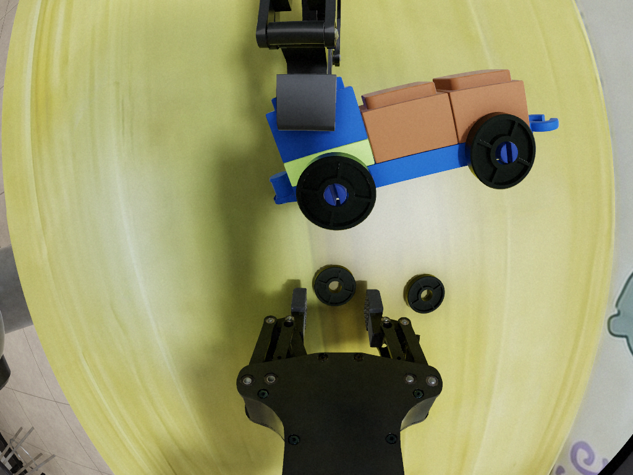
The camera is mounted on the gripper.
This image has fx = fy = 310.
**Question:** How far does the wheel at pixel (322, 294) lie from the point of view of this shot in centimetres? Return JSON.
**Answer:** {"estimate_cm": 19.5}

**Question:** Quick one: depth of the spot at (261, 362) in centimetres? Return JSON.
**Answer:** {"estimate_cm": 13.2}

**Question:** Is it the case that the spot at (350, 149) is closer to the camera than the spot at (311, 357)? Return JSON.
**Answer:** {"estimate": true}

**Question:** What is the distance between the camera and the spot at (363, 428) in centimetres? Return JSON.
**Answer:** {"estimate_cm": 9.9}

**Question:** Find the distance between the spot at (317, 136) and the camera. [centimetres] Return JSON.
**Answer:** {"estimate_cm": 9.8}

**Question:** If I'm looking through this camera, how far away is the spot at (6, 251) in centimetres? Return JSON.
**Answer:** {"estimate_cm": 36.3}

**Question:** Quick one: depth of the spot at (45, 365) in centimetres? Return JSON.
**Answer:** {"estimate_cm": 109.6}

**Question:** Could you work out the distance between the spot at (6, 251) and the wheel at pixel (322, 294) in centimetres? Return JSON.
**Answer:** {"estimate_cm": 61.4}

